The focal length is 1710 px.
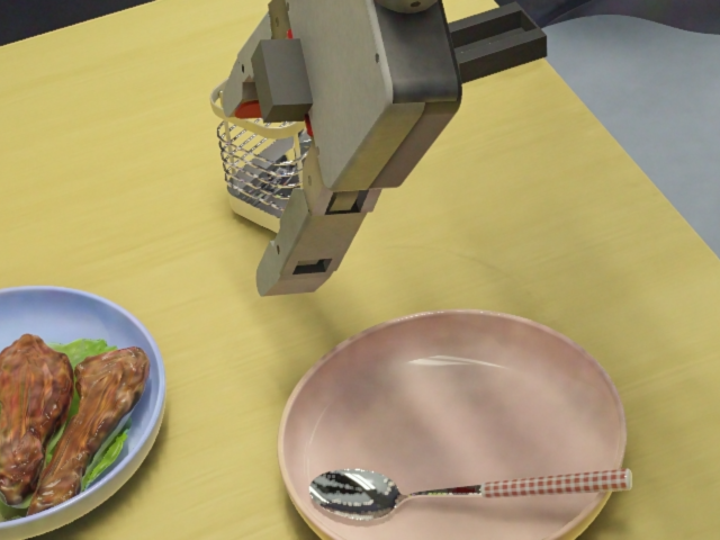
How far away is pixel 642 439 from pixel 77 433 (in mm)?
349

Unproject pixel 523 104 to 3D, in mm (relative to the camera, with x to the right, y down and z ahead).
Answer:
(126, -127, 1311)

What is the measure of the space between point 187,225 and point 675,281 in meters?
0.35

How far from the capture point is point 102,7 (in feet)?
6.69

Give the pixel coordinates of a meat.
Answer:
(26, 438)

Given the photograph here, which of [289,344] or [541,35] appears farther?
[541,35]

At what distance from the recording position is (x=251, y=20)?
1.43m

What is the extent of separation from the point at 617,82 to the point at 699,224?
13.23 inches

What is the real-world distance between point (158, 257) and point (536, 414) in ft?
1.02

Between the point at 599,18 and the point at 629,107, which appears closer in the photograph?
the point at 629,107

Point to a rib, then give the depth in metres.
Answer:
(111, 397), 1.070 metres

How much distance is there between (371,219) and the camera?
1.23 metres

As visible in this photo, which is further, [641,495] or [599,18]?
[599,18]

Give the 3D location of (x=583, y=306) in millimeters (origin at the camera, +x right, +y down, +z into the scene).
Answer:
(149, 24, 1141)

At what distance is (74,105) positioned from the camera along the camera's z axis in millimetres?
1366

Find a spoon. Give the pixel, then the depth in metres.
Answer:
[366,492], 1.031 metres

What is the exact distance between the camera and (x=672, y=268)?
116.0 cm

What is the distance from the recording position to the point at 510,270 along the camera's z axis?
3.850 ft

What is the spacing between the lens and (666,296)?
1140mm

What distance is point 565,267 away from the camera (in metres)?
1.17
